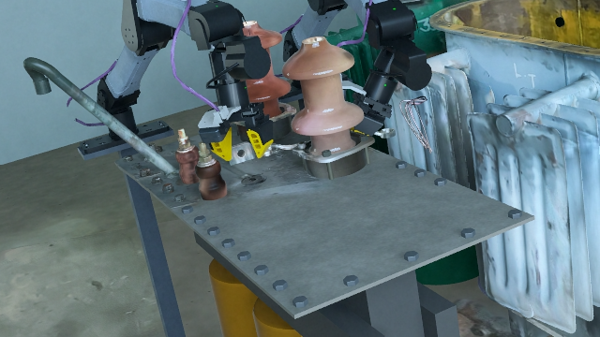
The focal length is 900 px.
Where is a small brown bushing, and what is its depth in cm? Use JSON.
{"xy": [211, 169], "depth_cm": 159.3}
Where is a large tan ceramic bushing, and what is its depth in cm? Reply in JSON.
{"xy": [325, 106], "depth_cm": 158.9}
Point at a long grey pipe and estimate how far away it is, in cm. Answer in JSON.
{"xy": [42, 66], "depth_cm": 161.8}
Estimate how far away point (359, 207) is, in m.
1.47
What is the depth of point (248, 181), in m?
1.66
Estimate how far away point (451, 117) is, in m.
2.15
